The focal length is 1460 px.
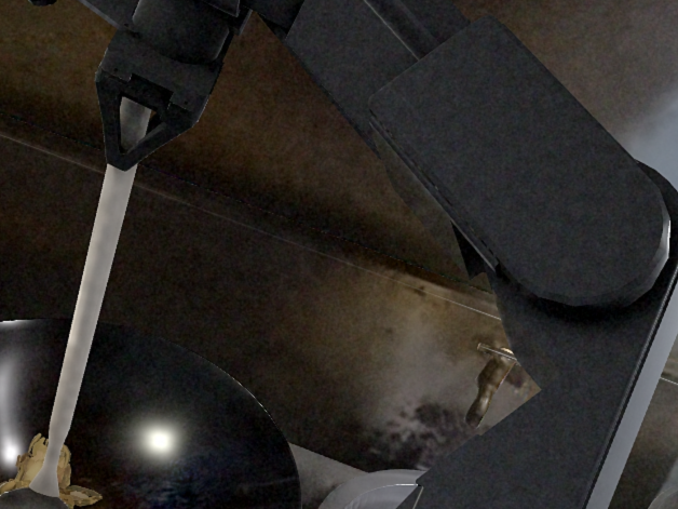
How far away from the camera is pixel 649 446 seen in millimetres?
1681

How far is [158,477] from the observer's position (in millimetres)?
1522

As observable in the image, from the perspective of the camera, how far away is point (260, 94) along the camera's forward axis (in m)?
1.666

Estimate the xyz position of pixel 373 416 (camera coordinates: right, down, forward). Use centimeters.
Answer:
(4.1, 19.3, 173.6)

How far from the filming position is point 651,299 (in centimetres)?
67.6

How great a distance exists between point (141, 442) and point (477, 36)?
2.981 feet

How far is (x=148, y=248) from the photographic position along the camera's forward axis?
5.506 feet

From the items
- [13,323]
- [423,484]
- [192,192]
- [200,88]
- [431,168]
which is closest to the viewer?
[423,484]

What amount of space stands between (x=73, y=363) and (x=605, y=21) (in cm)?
75.4

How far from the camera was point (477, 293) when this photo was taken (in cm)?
164.6

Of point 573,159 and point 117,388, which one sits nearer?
point 573,159

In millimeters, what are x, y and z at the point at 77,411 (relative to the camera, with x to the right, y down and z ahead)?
(-278, 166, 1547)

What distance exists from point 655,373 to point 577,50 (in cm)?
90.2

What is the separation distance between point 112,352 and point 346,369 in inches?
11.52

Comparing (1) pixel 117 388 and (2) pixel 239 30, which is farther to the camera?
(1) pixel 117 388

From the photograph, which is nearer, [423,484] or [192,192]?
[423,484]

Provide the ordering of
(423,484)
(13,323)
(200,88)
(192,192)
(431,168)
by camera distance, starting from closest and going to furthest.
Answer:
(423,484) < (431,168) < (200,88) < (13,323) < (192,192)

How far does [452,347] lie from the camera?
5.462ft

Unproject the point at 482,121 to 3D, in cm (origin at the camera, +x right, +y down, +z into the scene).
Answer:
(7.0, -6.5, 71.2)

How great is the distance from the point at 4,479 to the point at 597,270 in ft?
3.184

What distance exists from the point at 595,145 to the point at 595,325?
0.087m

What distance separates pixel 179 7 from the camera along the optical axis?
2.782 feet

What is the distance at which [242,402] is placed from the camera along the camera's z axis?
5.006 feet
